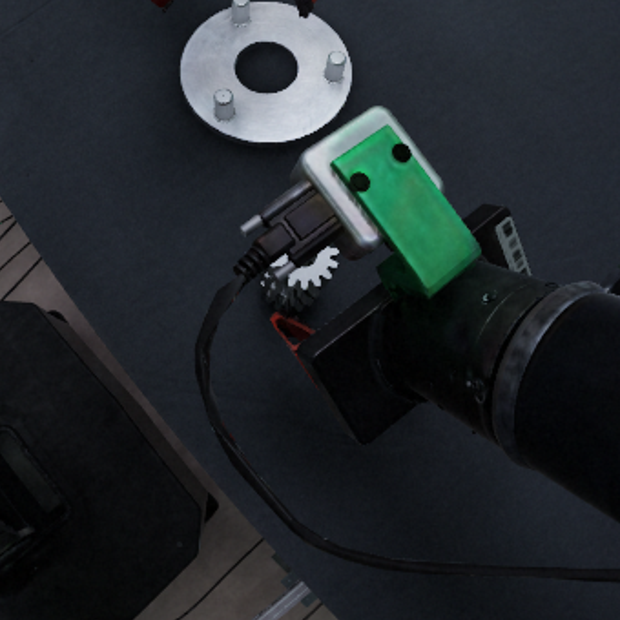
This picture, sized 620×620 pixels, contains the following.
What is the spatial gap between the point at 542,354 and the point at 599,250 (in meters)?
0.353

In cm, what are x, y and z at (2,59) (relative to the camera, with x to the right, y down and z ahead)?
(-26.1, -21.5, 43.4)

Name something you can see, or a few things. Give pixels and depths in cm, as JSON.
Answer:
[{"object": "silver carrier disc", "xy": [236, 112], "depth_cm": 43.6}]

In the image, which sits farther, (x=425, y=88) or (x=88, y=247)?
(x=425, y=88)

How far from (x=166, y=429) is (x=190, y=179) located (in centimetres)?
92.8

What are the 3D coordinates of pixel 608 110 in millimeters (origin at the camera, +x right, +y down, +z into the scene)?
(278, -181, 486)

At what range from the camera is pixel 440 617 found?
39.3 centimetres

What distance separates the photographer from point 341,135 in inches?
7.96

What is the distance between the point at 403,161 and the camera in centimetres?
20.0

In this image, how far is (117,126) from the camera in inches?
17.05

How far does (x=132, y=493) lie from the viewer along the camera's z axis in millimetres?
930

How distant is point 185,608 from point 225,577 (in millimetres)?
119

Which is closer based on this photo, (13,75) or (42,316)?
(13,75)

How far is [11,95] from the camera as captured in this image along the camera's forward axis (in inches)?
16.89

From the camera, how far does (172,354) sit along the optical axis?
40.7 centimetres

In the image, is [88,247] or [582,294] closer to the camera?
[582,294]

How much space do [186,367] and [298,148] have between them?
0.184 meters

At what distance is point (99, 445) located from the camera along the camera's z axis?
0.938 m
